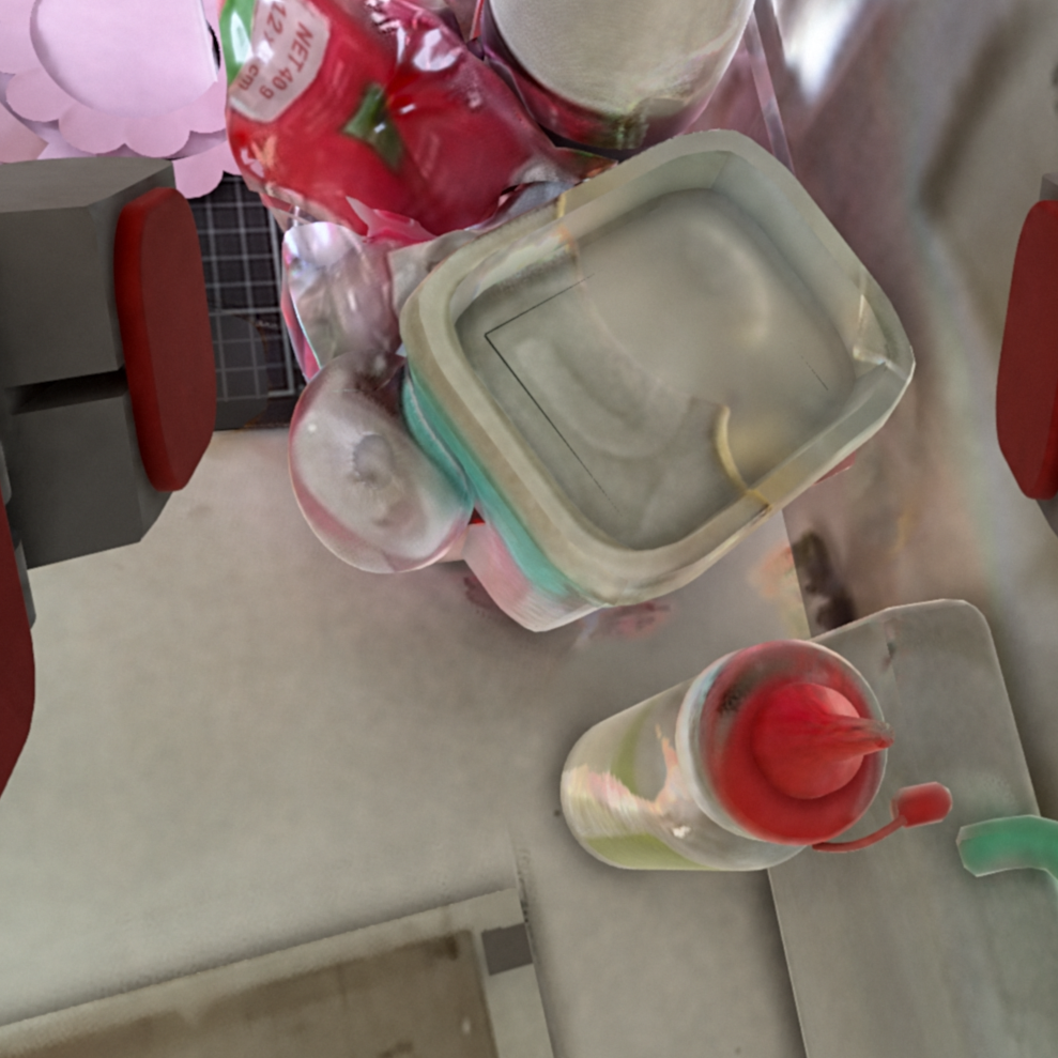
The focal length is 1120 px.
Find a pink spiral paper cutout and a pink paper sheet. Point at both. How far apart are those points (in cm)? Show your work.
Pink spiral paper cutout: pixel (155, 138), depth: about 38.5 cm
Pink paper sheet: pixel (106, 46), depth: about 39.2 cm
Gap across the image: about 4.0 cm
Depth gap = 39.2 - 38.5 = 0.7 cm
Total distance = sqrt(gap across the image^2 + depth gap^2) = sqrt(4.0^2 + 0.7^2) = 4.1 cm
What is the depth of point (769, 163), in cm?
29.2
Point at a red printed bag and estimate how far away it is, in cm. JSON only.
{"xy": [449, 137], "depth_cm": 29.5}
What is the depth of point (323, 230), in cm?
29.1
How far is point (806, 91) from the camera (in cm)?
36.5
